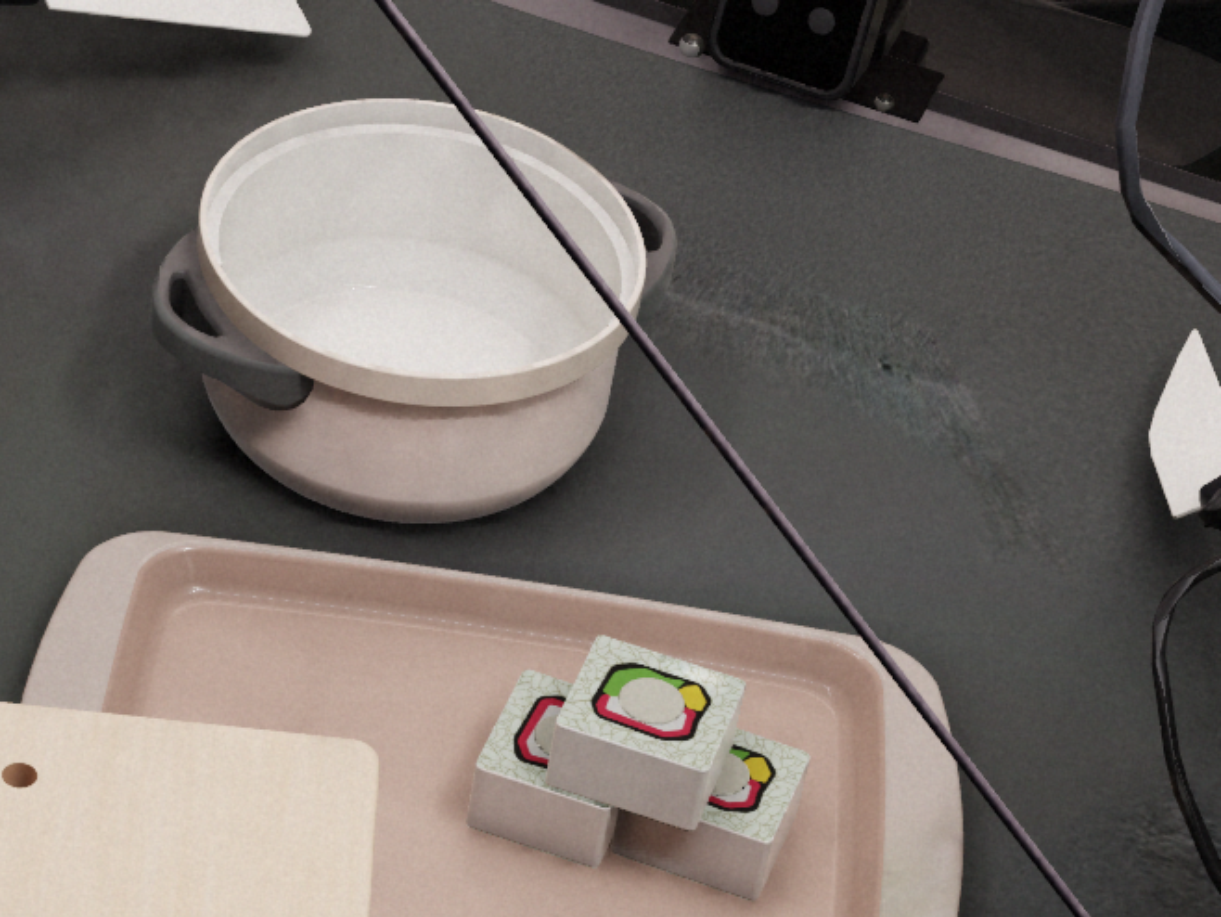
The physical width of the sushi slice at (616, 752) comes out to 4 centimeters.
